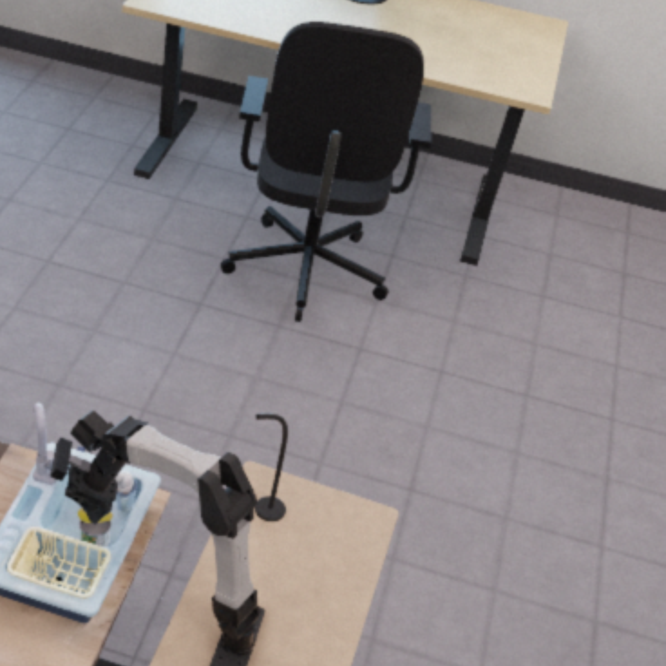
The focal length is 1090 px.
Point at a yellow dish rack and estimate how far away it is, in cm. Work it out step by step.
Location: (26, 551)
Opposite edges: (16, 548), (101, 576)
Size in pixels = √((101 − 16)² + (576 − 548)²) = 89 px
Physical size ≈ 18.7 cm
Distance = focal length × physical size ÷ size in pixels = 1090 × 18.7 ÷ 89 = 229.0 cm
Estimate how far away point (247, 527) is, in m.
2.024
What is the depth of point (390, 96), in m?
3.407
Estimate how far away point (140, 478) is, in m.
2.383
